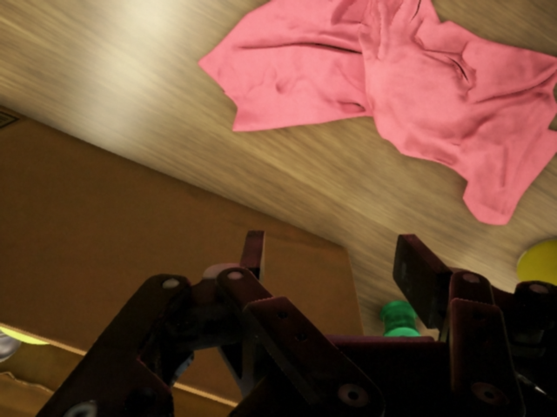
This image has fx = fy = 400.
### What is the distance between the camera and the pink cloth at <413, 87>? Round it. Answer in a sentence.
The estimated depth of the pink cloth at <413, 87> from the camera is 38 centimeters.

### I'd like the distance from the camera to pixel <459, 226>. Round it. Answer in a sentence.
In camera coordinates, pixel <459, 226> has a depth of 49 centimeters.

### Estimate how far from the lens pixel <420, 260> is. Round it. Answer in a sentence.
The range from the camera to pixel <420, 260> is 15 centimeters.

